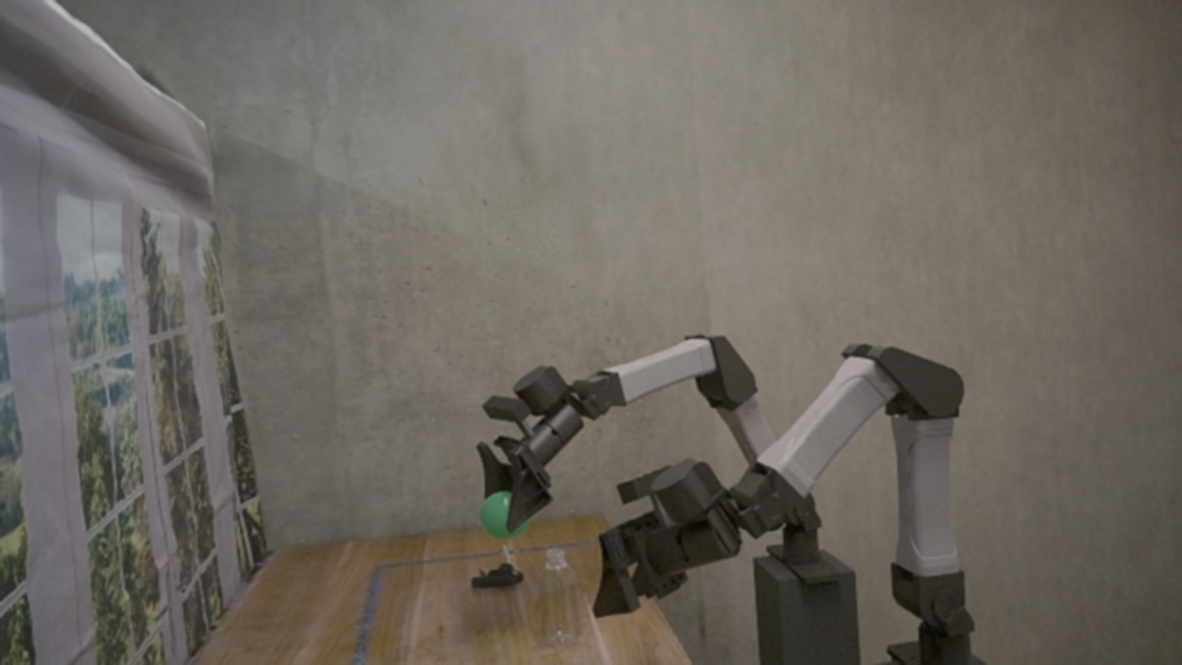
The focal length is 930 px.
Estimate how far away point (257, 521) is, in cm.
198.1
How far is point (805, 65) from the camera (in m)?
2.177
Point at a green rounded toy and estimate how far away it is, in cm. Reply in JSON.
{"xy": [493, 524], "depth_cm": 137.8}
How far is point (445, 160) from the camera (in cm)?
207.8
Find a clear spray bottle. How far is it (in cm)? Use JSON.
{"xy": [551, 593], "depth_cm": 137.7}
